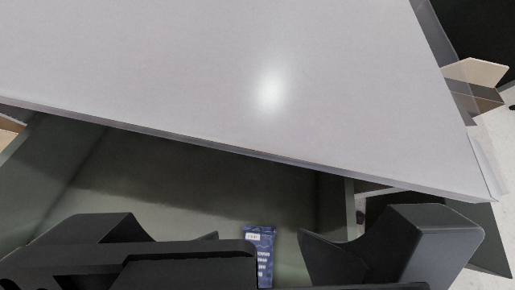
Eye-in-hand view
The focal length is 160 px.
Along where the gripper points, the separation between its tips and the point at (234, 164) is twenty-one centimetres.
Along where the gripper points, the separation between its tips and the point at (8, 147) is twelve centimetres.
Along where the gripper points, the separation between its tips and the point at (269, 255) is nine centimetres.
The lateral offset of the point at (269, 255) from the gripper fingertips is two centimetres right.
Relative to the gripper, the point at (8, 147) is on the left.
